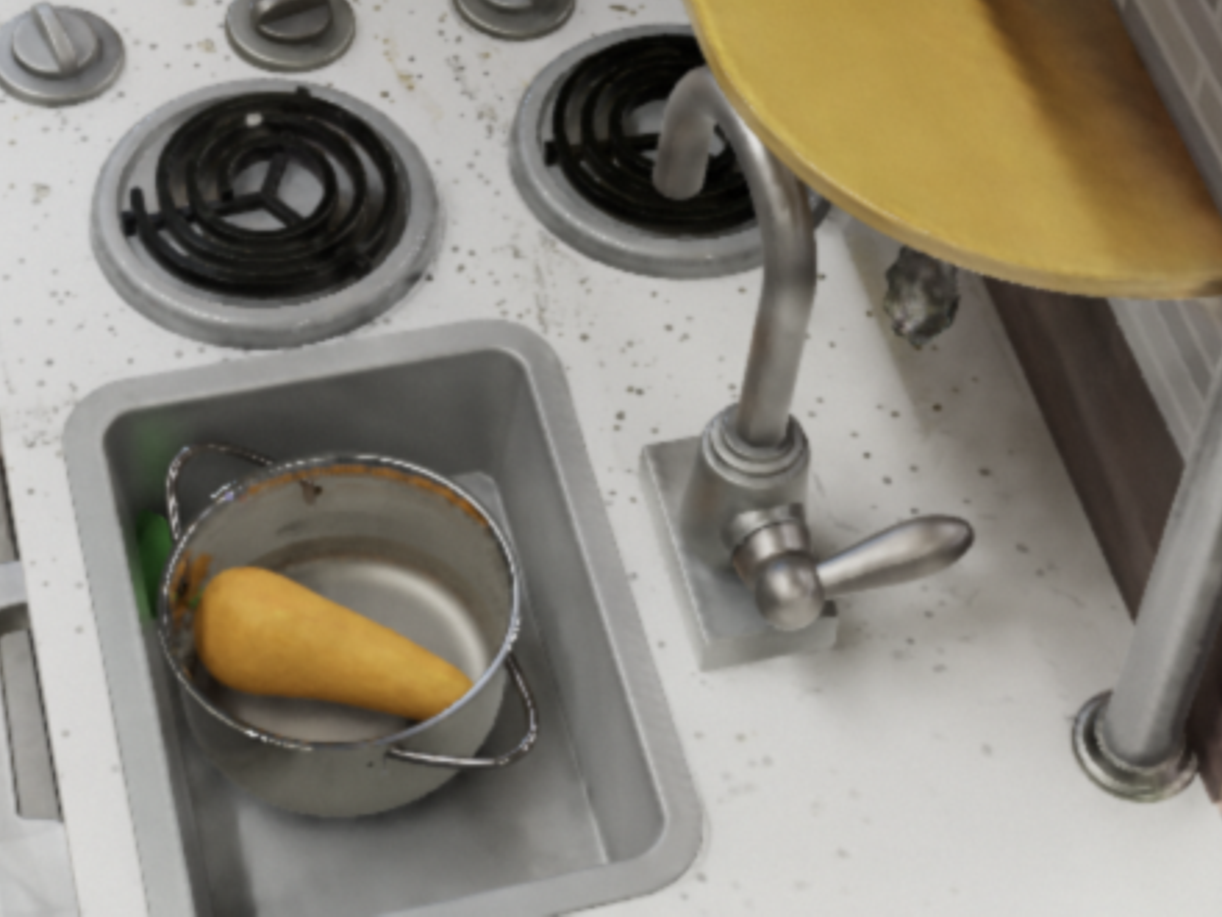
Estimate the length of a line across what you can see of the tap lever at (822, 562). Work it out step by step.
Physical span ≈ 7.3 cm
Edges: (750, 591), (945, 514)
Span in pixels = sqrt((945 - 750)^2 + (591 - 514)^2) = 210 px
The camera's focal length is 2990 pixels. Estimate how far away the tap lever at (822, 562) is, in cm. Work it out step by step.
Distance from the camera = focal length * physical span / span in pixels = 2990 * 7.3 / 210 = 103.9 cm
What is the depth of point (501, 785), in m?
1.096
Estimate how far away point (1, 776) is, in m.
1.149
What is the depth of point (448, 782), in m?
1.095
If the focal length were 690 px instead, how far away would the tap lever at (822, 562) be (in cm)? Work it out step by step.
Distance from the camera = focal length * physical span / span in pixels = 690 * 7.3 / 210 = 24.0 cm
